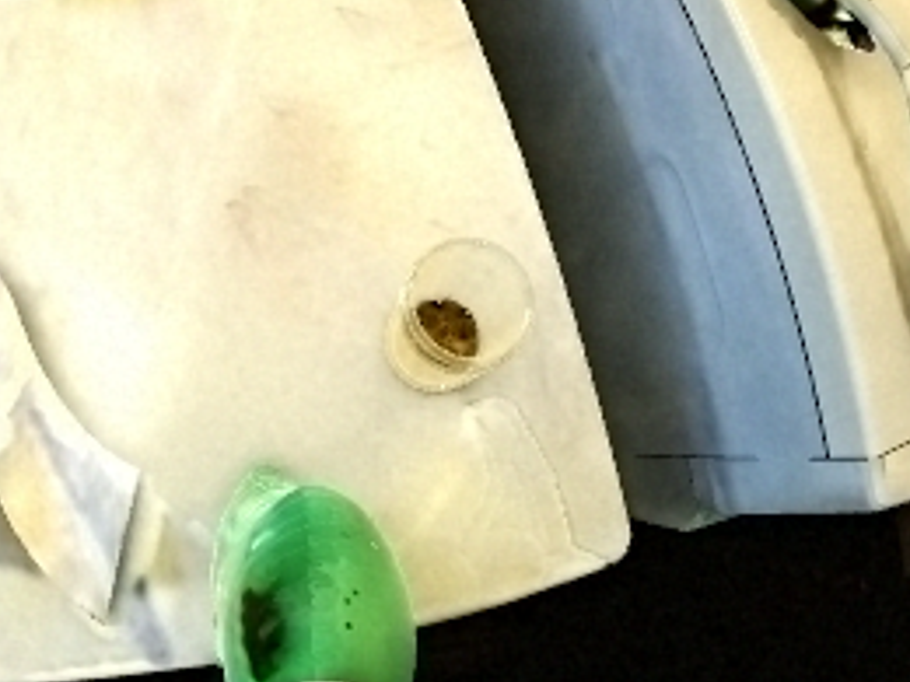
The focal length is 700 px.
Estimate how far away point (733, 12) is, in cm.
28.1
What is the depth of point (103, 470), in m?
0.318
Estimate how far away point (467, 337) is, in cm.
32.3
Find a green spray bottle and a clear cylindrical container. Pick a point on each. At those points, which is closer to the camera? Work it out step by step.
Green spray bottle: pixel (355, 603), depth ≈ 15.5 cm
Clear cylindrical container: pixel (505, 316), depth ≈ 27.5 cm
Depths: 15.5 < 27.5
Answer: green spray bottle
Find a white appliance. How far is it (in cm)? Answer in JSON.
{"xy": [771, 487], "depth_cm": 33.8}
